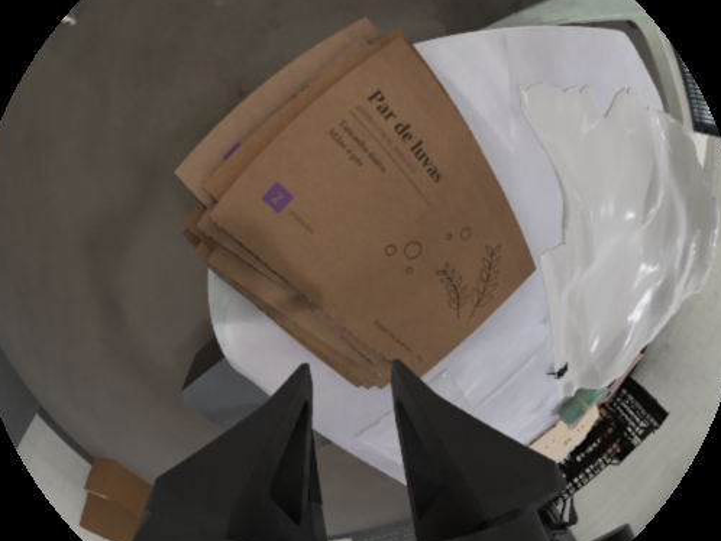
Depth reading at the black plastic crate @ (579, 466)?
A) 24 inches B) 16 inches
B

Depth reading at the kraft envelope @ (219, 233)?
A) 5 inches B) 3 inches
A

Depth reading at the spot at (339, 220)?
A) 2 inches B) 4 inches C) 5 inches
C

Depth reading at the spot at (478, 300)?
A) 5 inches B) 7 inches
B

